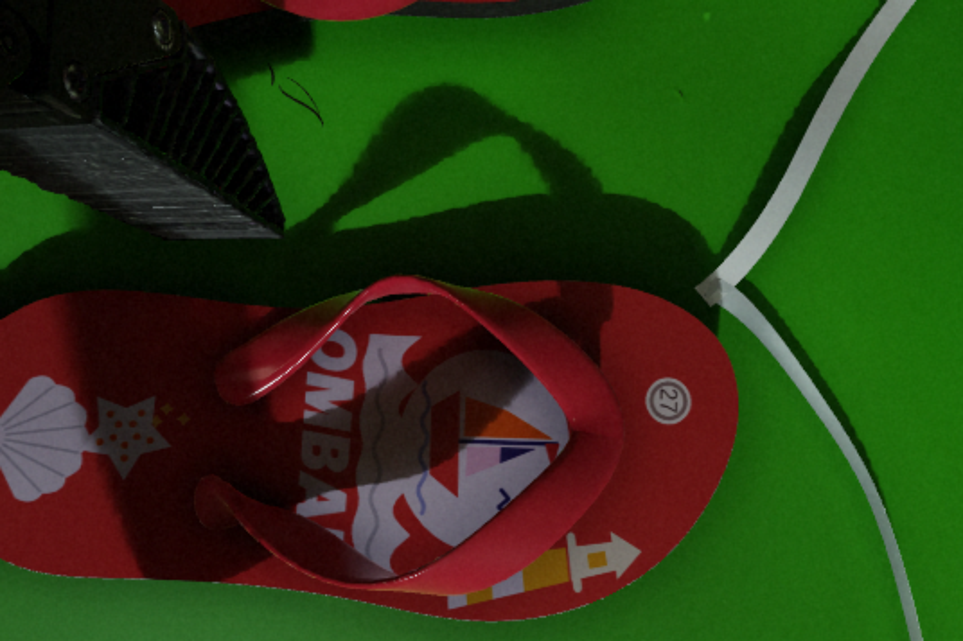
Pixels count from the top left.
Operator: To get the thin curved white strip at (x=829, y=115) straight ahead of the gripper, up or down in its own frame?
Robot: Up
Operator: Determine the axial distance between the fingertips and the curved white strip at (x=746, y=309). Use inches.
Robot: 2.4 inches
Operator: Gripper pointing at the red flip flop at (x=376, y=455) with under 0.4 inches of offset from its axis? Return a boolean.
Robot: False
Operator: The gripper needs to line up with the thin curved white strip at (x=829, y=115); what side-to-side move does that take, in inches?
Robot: 5.2 inches to the right
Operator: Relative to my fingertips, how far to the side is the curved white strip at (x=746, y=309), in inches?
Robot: 4.3 inches to the right
